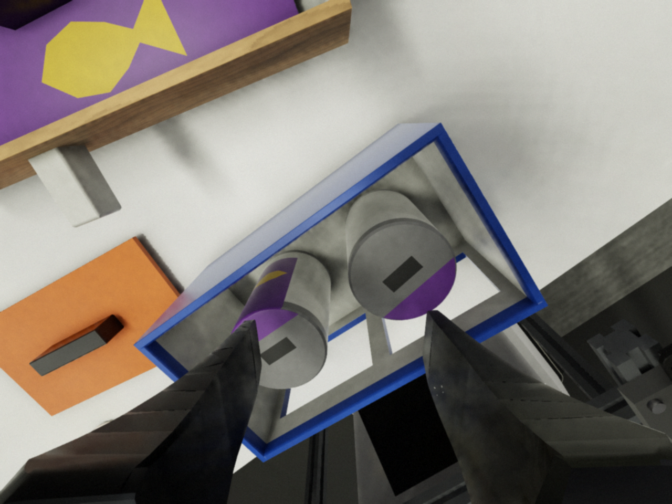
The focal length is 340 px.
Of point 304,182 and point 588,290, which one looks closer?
point 304,182

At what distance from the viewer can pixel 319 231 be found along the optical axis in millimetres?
207

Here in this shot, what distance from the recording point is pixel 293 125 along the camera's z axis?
193mm

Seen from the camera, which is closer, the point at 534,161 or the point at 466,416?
the point at 466,416

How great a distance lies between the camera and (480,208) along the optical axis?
0.121m

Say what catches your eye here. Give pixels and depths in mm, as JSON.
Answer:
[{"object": "tin", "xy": [380, 238], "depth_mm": 133}, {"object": "wooden box", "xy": [55, 150], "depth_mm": 123}]

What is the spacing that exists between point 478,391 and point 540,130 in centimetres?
17.4

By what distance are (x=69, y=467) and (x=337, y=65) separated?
19.1 cm

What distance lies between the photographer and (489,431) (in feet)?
0.236

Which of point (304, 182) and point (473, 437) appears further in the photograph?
point (304, 182)

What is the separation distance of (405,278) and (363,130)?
9.8cm

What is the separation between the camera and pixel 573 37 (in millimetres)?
177

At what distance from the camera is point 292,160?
20.0 cm

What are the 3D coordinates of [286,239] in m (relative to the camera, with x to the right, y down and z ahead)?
(-0.018, -0.005, 0.126)

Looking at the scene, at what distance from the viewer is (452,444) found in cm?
9.7

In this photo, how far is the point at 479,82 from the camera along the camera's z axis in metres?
0.185

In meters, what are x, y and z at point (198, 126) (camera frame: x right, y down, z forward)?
(-0.078, -0.071, 0.194)
